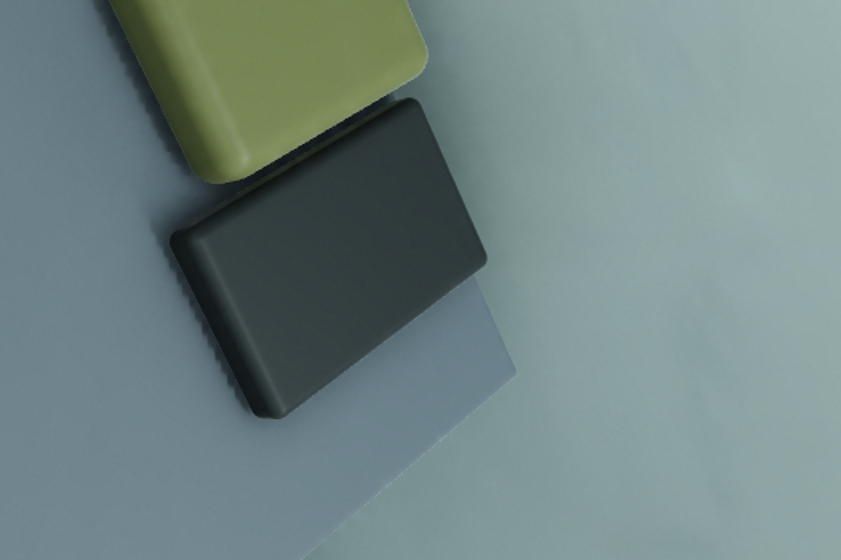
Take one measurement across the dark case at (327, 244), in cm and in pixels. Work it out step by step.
Actual size ≈ 12.0 cm
Endpoints: (281, 166), (385, 340)
Size in pixels = √((385 - 281)² + (340 - 166)²) = 203 px
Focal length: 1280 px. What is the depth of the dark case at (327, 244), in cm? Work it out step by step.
Depth = focal length · actual size / size in pixels = 1280 · 12.0 / 203 = 75.7 cm
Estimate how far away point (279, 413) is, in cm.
70.9
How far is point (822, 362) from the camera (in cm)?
81.8
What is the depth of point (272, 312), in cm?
71.1
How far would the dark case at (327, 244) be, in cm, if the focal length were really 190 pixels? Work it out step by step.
Depth = focal length · actual size / size in pixels = 190 · 12.0 / 203 = 11.2 cm
